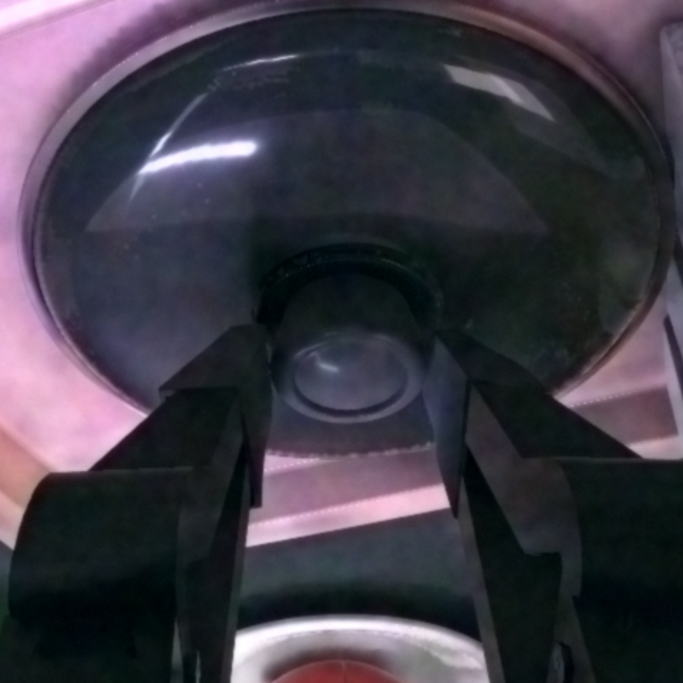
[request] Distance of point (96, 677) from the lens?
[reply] Approximately 0.117 m
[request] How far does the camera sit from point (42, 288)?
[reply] Approximately 0.204 m
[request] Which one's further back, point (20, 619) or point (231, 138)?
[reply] Point (231, 138)
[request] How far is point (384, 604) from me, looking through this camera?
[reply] Approximately 0.317 m
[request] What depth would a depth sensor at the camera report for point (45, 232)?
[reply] Approximately 0.191 m
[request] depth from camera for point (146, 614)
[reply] Approximately 0.124 m
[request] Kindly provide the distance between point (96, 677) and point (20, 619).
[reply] Approximately 0.013 m
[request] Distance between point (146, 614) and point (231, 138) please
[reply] Approximately 0.078 m
